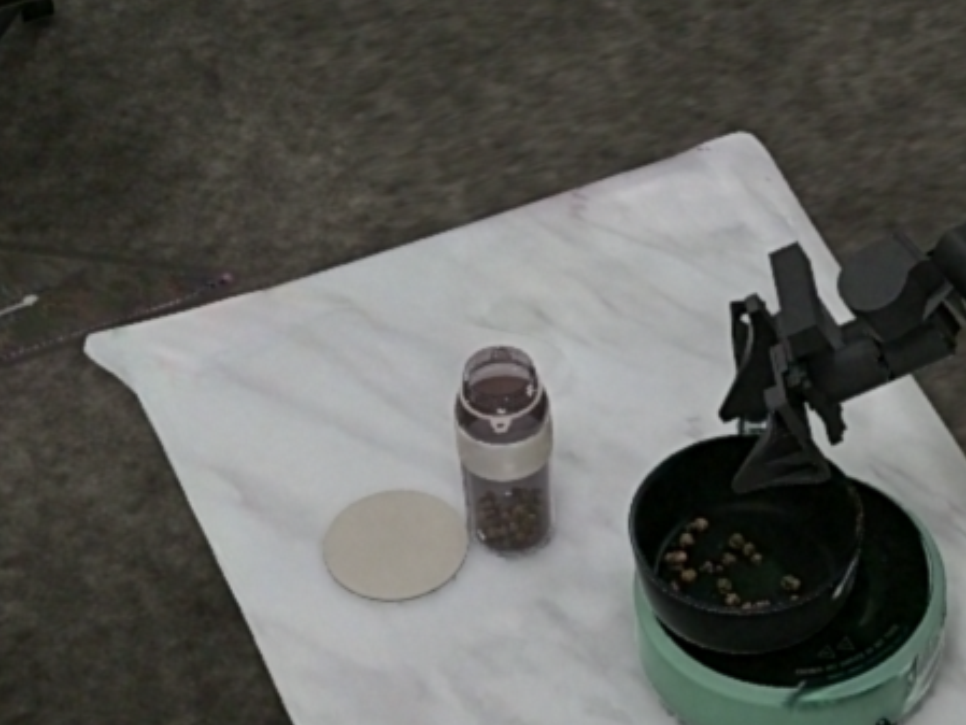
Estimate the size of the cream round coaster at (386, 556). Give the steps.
True size ≈ 12.7 cm
Opposite edges: (322, 546), (468, 546)
Size in the image = 468 - 322 = 146 px
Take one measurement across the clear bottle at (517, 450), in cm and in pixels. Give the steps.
True size ≈ 7.9 cm
Opposite edges: (458, 452), (552, 449)
Size in the image = √((552 - 458)² + (452 - 449)²) = 94 px
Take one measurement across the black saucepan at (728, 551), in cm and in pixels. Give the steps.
True size ≈ 19.6 cm
Opposite edges: (645, 596), (853, 485)
Size in the image = √((853 - 645)² + (596 - 485)²) = 236 px
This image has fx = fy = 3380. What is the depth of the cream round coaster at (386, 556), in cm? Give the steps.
Distance from the camera = focal length · true size / size in the image = 3380 · 12.7 / 146 = 294.0 cm
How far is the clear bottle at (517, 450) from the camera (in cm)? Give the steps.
Distance from the camera = focal length · true size / size in the image = 3380 · 7.9 / 94 = 284.1 cm
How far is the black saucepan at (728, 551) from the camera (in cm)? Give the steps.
Distance from the camera = focal length · true size / size in the image = 3380 · 19.6 / 236 = 280.7 cm
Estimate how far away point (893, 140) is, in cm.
436.6
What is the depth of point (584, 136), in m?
4.371
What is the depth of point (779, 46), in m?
4.494
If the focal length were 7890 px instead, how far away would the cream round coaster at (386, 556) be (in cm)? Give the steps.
Distance from the camera = focal length · true size / size in the image = 7890 · 12.7 / 146 = 686.3 cm
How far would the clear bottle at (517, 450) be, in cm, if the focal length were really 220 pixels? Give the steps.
Distance from the camera = focal length · true size / size in the image = 220 · 7.9 / 94 = 18.5 cm
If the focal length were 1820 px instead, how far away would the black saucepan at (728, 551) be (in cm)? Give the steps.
Distance from the camera = focal length · true size / size in the image = 1820 · 19.6 / 236 = 151.2 cm
